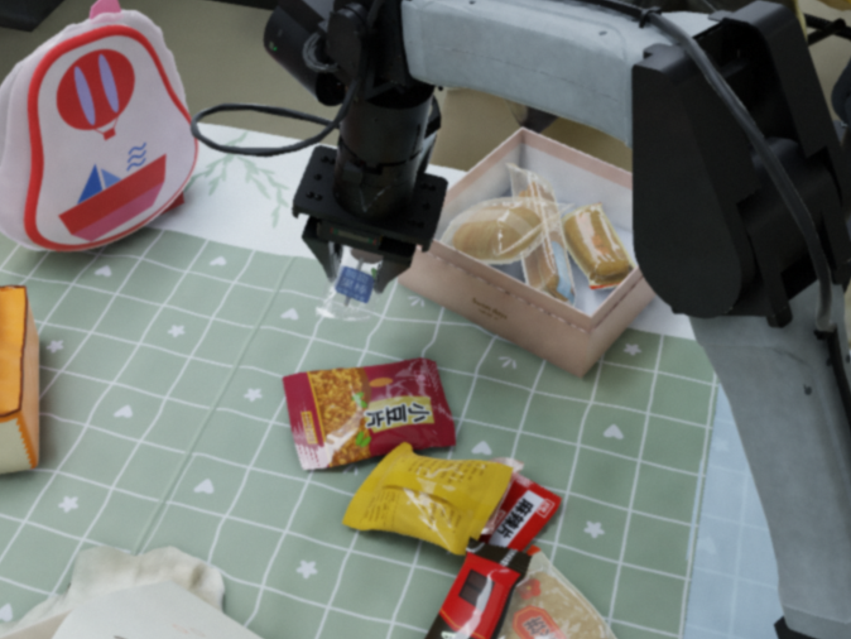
Prompt: The dark red snack packet at [335, 419]: how wide? Report lengths in millimeters. Digits only.
Response: 129

Prompt: Is the wrapped bun nearer the camera than the yellow snack packet at [388, 498], or is it the reverse?
Response: yellow snack packet

Prompt: What's the z-distance of the round rice cracker packet at [549, 609] from the camera? Report lengths in millimeters. Digits only.
Response: 770

